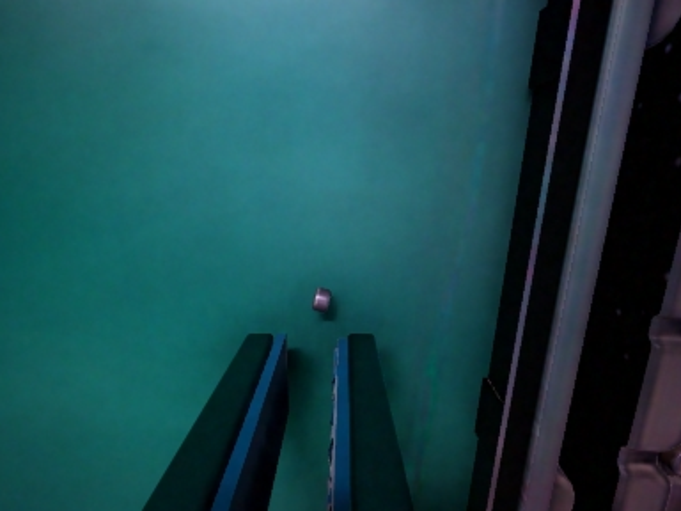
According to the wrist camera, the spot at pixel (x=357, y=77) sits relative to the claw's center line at 66 millimeters up.
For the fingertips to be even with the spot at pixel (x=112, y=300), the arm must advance 10 millimeters.
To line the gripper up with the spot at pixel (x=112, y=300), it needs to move 49 millimeters left.
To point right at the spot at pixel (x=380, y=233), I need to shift 16 millimeters right and 31 millimeters up.
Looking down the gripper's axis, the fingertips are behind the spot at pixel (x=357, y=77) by 10 millimeters.
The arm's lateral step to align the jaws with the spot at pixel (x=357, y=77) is 10 millimeters right.
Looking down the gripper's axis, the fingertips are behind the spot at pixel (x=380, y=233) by 10 millimeters.
